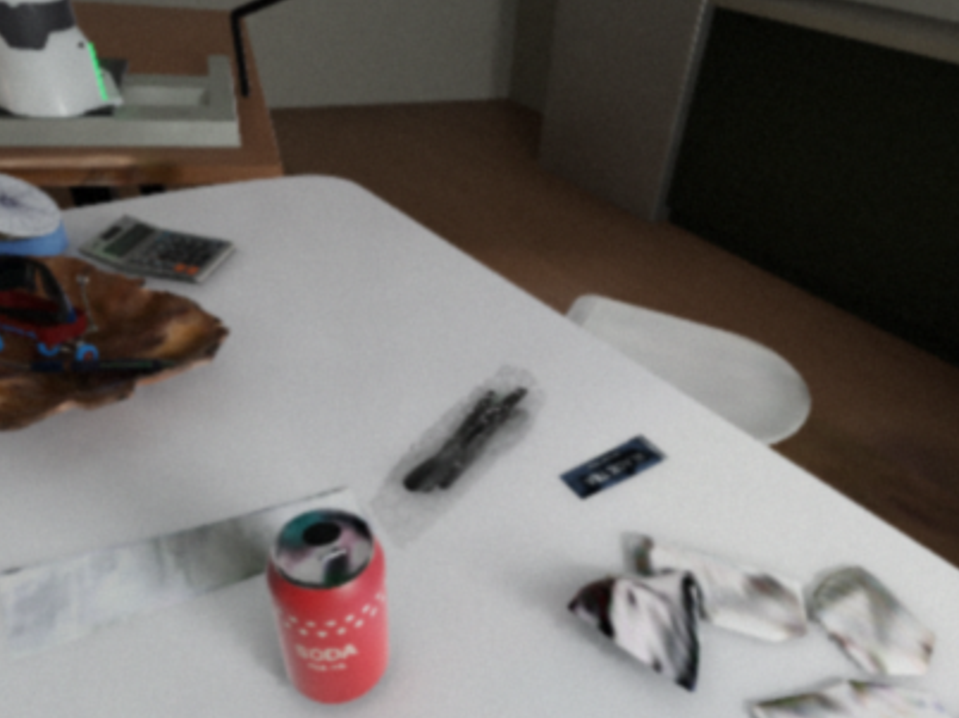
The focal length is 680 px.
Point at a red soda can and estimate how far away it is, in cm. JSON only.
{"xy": [311, 614], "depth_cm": 36.0}
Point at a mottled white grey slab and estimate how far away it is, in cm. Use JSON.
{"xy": [881, 638], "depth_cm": 50.7}
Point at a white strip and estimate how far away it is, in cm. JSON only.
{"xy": [82, 609], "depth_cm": 46.2}
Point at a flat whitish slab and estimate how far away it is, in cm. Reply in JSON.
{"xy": [766, 611], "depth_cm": 51.5}
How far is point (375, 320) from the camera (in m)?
0.777
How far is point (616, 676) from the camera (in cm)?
46.9
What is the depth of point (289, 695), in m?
0.434
